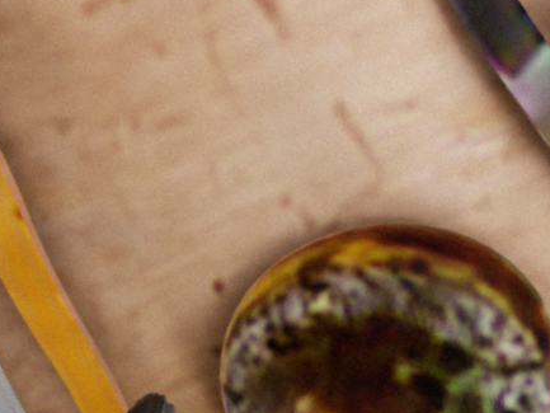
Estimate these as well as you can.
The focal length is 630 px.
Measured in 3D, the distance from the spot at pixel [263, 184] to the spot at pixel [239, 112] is 1.4 centimeters.
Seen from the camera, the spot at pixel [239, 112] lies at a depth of 11.3 centimeters.
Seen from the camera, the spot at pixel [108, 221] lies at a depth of 12.6 centimeters.
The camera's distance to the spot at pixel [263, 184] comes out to 11.7 centimeters.
